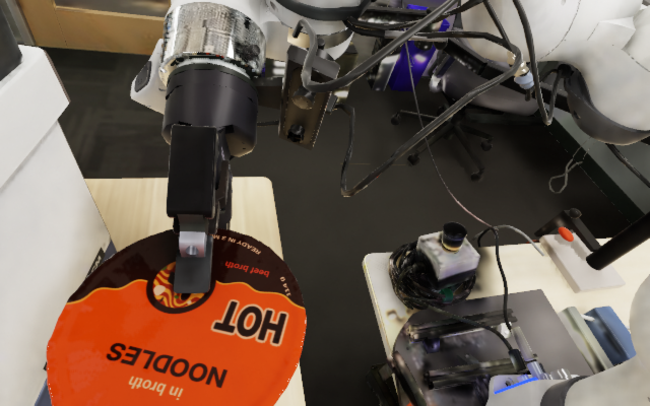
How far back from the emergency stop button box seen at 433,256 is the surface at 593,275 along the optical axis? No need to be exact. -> That's about 0.13 m.
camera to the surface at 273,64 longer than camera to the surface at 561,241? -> Yes.
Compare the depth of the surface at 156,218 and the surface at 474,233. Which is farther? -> It would be the surface at 474,233.
